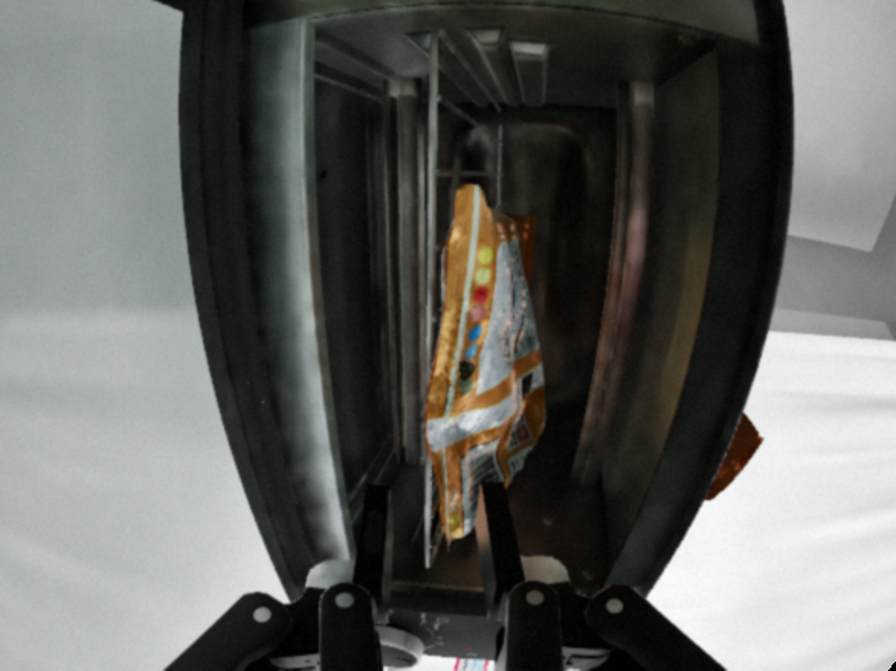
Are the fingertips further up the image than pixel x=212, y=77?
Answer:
no
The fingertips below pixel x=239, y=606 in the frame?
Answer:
no
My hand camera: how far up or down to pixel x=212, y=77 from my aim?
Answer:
13.1 centimeters up
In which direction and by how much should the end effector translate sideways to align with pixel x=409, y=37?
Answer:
0.9 centimeters left
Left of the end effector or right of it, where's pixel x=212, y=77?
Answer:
left
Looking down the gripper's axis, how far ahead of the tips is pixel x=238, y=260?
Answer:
2.6 centimeters
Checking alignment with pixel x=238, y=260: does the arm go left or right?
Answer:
left
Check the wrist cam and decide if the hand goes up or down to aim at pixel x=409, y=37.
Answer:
up
